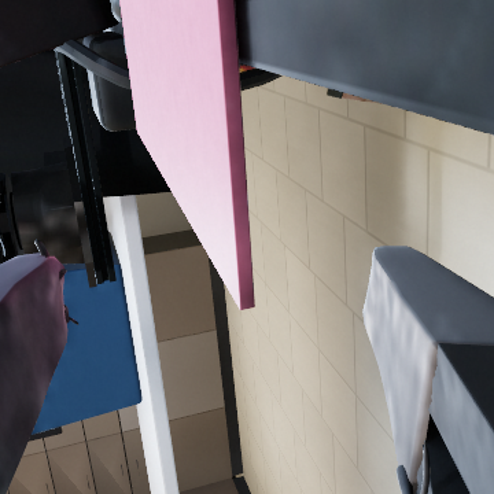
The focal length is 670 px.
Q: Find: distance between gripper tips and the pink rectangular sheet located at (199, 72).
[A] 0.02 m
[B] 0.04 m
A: B
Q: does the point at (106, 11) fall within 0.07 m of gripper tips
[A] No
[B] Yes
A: A
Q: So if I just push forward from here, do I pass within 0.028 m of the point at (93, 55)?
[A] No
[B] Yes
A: A
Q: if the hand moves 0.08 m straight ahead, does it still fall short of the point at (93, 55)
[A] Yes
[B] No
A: A
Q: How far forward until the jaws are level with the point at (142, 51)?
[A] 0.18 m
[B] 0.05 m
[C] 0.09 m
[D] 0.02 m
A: C
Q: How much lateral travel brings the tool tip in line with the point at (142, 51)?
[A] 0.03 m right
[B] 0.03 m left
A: B
